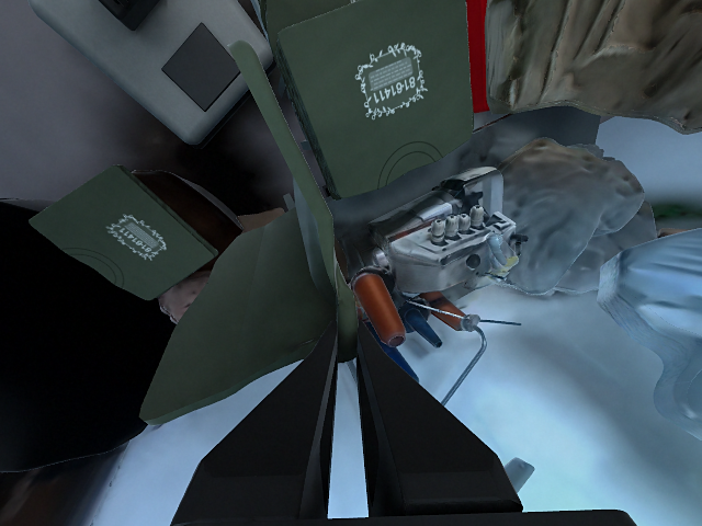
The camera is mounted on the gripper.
distance between the grey overlock sewing machine at [429, 254] and the spot at [298, 460]: 440 mm
camera proximity the orange thread cone at [369, 284] vs the small blue thread cone at [427, 331]: the orange thread cone
direct distance the spot at [404, 57]–the small blue thread cone at [427, 331]: 574 mm
the grey overlock sewing machine at [429, 254] or the spot at [289, 480] in front: the spot at [289, 480]
depth of the thread stand at [467, 320]: 447 mm
